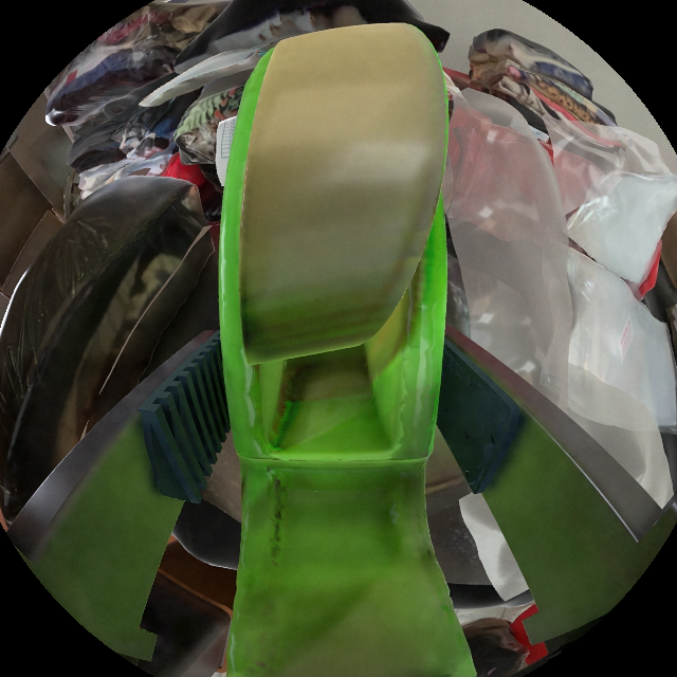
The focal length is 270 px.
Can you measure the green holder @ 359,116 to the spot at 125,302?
approx. 19.9 cm
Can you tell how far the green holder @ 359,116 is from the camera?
approx. 2.3 cm
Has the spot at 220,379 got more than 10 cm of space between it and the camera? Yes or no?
no
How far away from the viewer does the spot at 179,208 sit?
approx. 15.7 cm
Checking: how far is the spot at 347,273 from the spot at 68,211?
approx. 73.8 cm
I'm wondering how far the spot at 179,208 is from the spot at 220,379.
approx. 16.7 cm
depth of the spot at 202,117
approx. 14.2 cm
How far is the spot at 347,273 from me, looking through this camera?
approx. 3.3 cm
